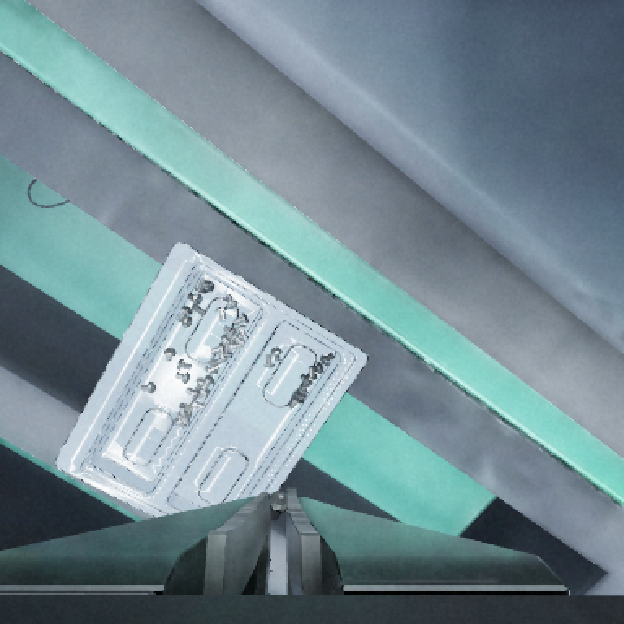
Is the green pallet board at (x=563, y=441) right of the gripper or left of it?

right

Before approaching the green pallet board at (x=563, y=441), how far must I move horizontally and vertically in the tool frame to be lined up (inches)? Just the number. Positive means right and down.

7, 1

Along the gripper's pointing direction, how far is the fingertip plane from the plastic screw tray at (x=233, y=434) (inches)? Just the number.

5

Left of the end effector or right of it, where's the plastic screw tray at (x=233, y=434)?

left

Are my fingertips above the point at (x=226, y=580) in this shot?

yes

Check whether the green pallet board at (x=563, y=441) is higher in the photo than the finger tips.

yes

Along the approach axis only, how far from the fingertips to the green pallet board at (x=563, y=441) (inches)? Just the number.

5

